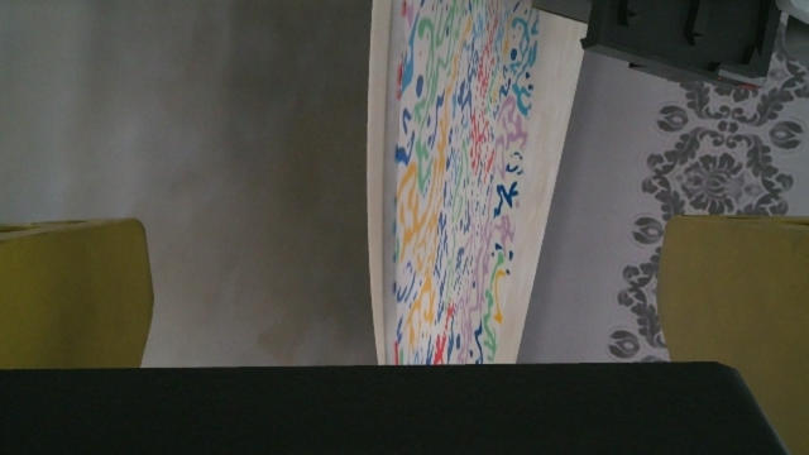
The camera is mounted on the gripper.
> lateral delta fingertips to the surface at (539, 80)
Reply in plain English.
The side offset from the fingertips to the surface at (539, 80) works out to 5.7 cm to the right.
> Before grasping the surface at (444, 335), what lateral and vertical alignment move is needed? Reply in plain English.
For a straight-on approach to the surface at (444, 335), shift the end effector 1.0 cm to the right and 8.5 cm down.
> Give the straight-line distance between the surface at (410, 9) and the tool tip. Reply in plain English.
The surface at (410, 9) lies roughly 6.6 cm from the fingertips.
> how far do the fingers have to go forward to get to the surface at (539, 80)
Reply in plain English.
In the gripper's forward direction, the gap from the tips to the surface at (539, 80) measures 27.7 cm.
> How far past the fingertips, in the pointing direction, is the surface at (444, 335)? Reply in plain English.
The surface at (444, 335) lies ahead of the gripper tips, along the gripper axis, by 11.6 cm.
